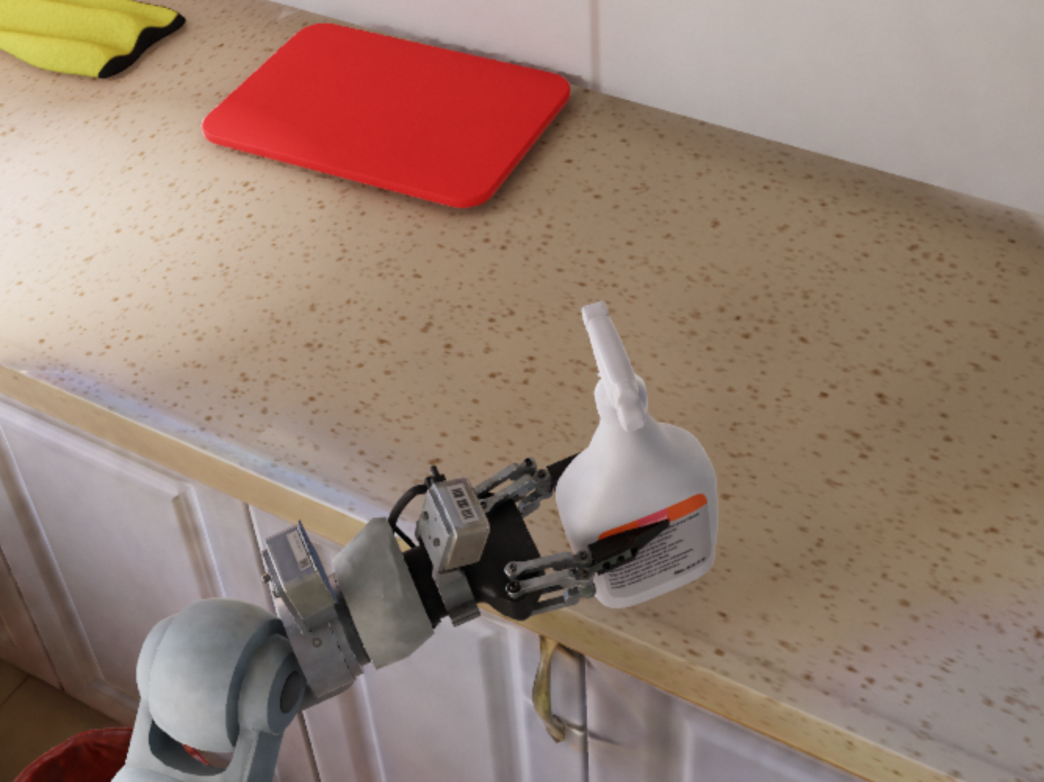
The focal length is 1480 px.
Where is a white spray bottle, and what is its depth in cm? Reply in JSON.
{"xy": [620, 498], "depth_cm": 93.3}
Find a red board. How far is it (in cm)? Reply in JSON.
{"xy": [434, 97], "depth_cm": 157.2}
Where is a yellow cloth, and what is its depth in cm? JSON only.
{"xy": [61, 25], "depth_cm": 170.9}
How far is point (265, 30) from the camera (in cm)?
172.0
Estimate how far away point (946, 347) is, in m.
1.281
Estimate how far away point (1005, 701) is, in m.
1.020
